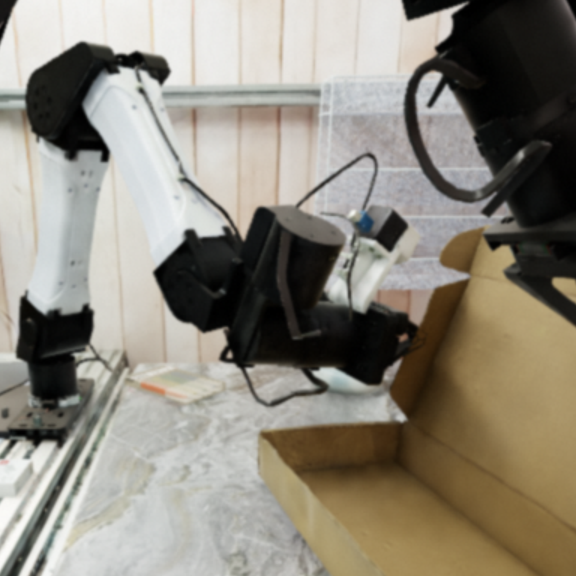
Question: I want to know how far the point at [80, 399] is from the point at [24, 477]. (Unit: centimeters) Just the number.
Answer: 20.1

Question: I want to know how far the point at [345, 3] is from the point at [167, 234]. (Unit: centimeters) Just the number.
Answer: 66.3

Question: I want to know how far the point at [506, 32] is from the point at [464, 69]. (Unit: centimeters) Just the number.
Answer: 2.5

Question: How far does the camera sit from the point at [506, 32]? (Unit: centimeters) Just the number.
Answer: 32.1

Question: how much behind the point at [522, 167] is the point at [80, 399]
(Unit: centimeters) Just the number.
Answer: 42.3

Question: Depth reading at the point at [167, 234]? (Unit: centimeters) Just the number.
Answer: 53.5

